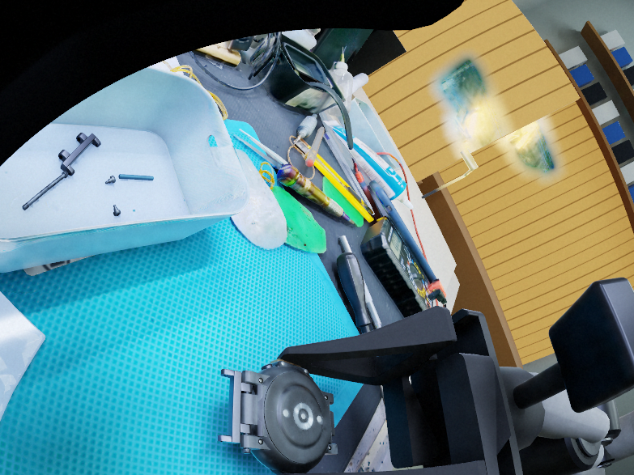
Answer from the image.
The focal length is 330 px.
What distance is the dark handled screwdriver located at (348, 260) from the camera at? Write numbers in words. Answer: Two hundred seventy-four millimetres
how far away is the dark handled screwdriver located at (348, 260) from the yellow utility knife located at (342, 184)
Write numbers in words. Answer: One hundred nineteen millimetres
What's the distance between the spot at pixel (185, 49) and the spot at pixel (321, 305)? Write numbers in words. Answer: Two hundred thirty-seven millimetres
